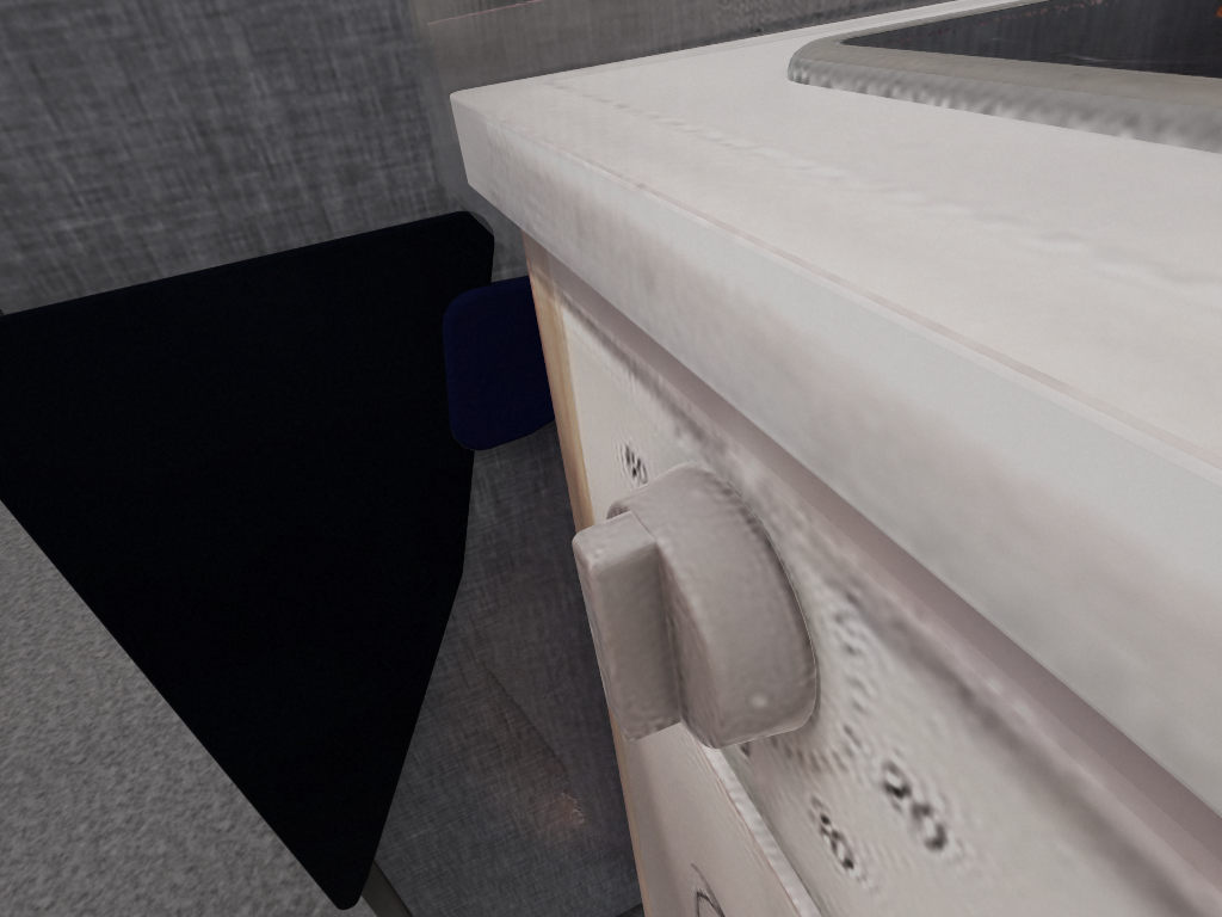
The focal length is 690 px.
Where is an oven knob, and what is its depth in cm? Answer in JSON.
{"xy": [659, 591], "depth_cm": 9.5}
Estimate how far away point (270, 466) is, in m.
0.251
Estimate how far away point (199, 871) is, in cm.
65.7
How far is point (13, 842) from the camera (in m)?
0.700
